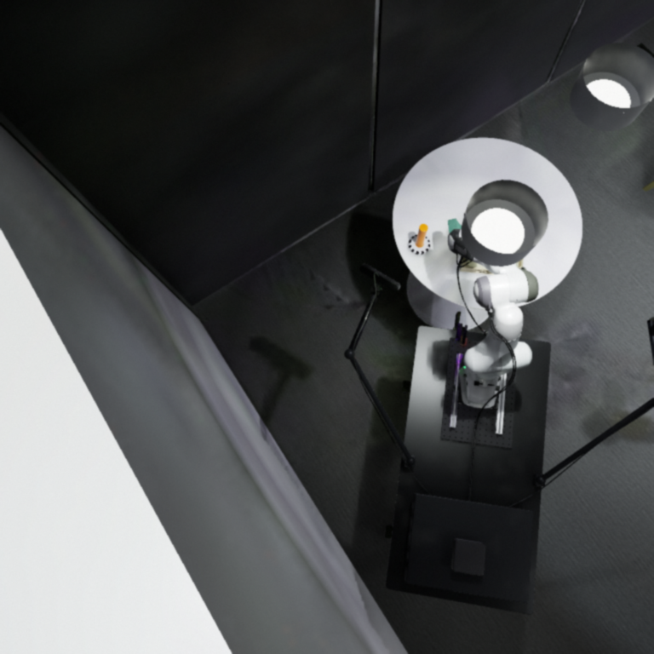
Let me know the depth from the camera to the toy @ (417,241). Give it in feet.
About 8.7 ft.
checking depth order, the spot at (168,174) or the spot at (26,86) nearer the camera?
The spot at (26,86).
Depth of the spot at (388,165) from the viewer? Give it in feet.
Maybe 12.4 ft.
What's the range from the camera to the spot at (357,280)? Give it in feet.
Roughly 12.6 ft from the viewpoint.
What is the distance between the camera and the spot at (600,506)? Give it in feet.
About 11.1 ft.
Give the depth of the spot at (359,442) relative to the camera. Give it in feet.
11.7 ft.
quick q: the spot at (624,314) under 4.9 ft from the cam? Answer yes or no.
No
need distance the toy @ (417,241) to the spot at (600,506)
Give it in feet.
6.7 ft or so.
